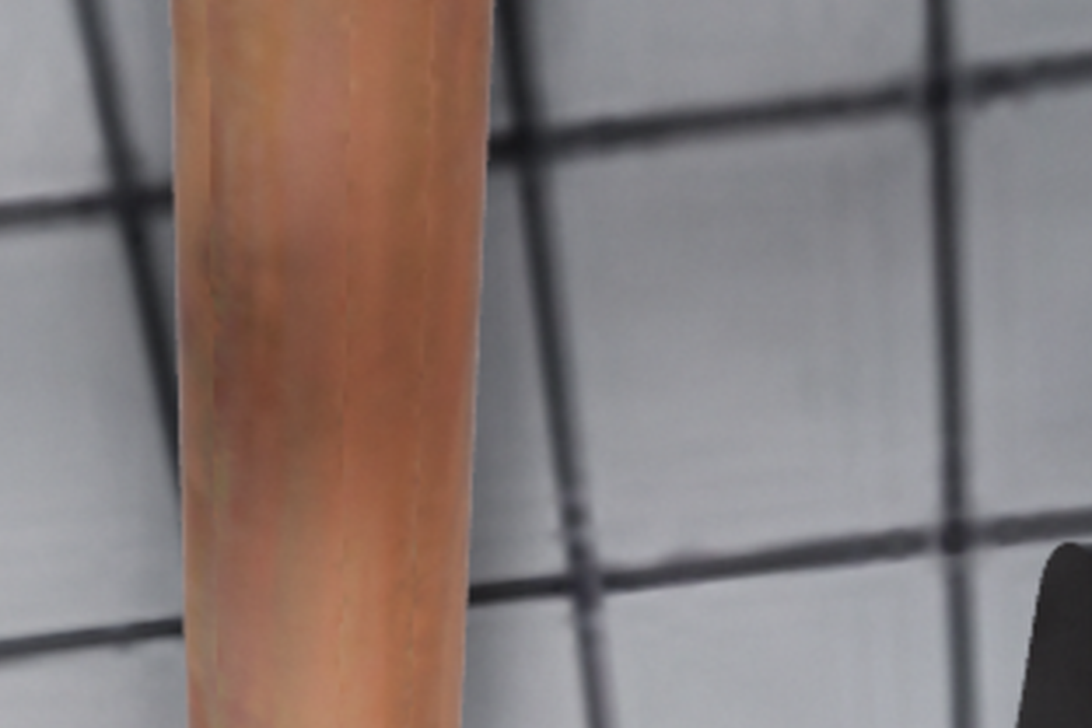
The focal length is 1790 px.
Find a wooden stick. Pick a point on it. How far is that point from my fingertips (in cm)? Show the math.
Where the fingertips would meet: at (342, 662), depth ≈ 10.1 cm
Wooden stick: at (302, 505), depth ≈ 15.5 cm
Forward = object depth - fingertip depth = 15.5 - 10.1 = 5.4 cm
Right of the fingertips ≈ -0.3 cm
Down from the fingertips ≈ -0.2 cm
Straight-line distance = √(forward² + right² + down²) = √(5.4² + (-0.3)² + (-0.2)²) = 5.4 cm
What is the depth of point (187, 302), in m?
0.156
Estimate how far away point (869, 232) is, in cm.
17.4
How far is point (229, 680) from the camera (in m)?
0.166
